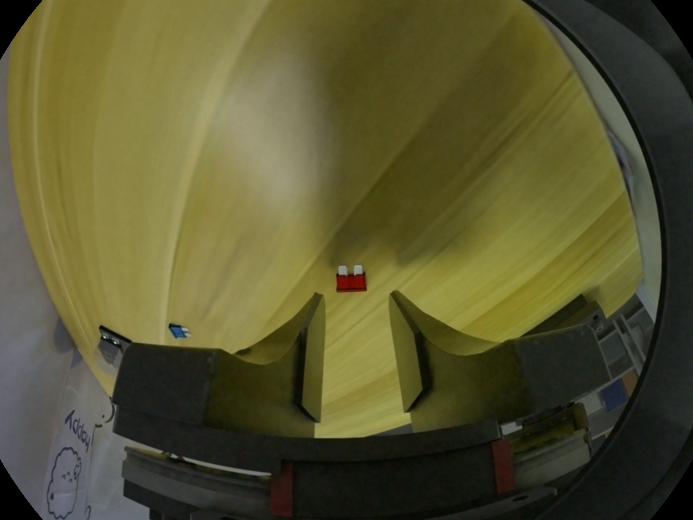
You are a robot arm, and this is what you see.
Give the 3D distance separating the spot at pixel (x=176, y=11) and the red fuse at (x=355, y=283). That's roughly 178 millimeters.
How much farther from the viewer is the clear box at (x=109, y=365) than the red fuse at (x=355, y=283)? Roughly 56 millimeters.
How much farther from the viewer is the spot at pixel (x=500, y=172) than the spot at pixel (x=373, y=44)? by 37 millimeters
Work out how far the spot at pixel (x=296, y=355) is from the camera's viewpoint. Depth: 87 millimeters.
